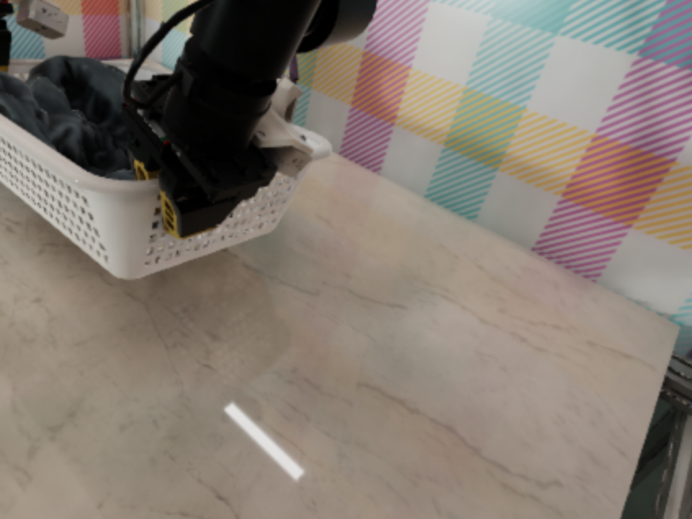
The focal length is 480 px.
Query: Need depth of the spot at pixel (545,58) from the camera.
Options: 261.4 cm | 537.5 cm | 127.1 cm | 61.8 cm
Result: 61.8 cm
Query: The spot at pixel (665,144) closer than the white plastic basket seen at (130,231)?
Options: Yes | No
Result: No
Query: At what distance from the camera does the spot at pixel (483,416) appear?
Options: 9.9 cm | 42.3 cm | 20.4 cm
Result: 42.3 cm
